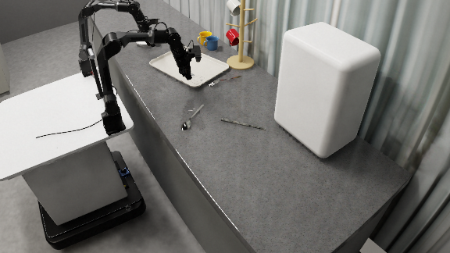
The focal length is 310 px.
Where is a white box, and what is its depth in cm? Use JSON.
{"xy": [313, 83], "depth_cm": 101.7}
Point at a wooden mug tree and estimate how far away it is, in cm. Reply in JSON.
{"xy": [244, 63], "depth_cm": 166.9}
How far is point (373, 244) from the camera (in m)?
1.525
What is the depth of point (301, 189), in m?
1.009
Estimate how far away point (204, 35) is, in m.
1.871
